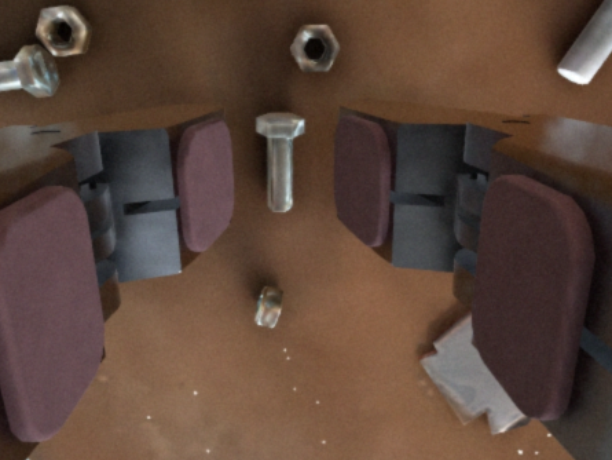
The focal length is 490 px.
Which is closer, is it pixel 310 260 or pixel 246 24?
pixel 246 24

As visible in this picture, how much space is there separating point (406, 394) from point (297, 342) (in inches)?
1.94

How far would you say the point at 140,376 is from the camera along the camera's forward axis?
0.188 metres

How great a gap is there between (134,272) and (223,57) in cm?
7.7

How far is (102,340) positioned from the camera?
0.249 ft

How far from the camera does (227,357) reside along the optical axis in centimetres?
18.7

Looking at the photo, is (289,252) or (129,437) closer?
(289,252)

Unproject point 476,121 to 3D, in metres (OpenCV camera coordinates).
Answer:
(0.032, -0.021, 0.092)

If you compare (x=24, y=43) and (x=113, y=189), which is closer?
(x=113, y=189)

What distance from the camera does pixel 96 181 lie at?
0.099 m

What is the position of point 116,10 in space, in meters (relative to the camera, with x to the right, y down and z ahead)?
(-0.057, -0.066, 0.143)

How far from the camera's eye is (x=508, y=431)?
205mm

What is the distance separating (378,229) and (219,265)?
7.9 centimetres

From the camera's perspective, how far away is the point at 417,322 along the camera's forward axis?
0.186 metres

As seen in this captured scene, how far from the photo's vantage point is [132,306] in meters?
0.178

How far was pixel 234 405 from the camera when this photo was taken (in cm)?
19.5

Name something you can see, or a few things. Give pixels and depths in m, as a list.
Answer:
- small pin (597, 40): 0.143 m
- metal bolt (277, 137): 0.145 m

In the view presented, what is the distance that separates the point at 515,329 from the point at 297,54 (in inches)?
4.15
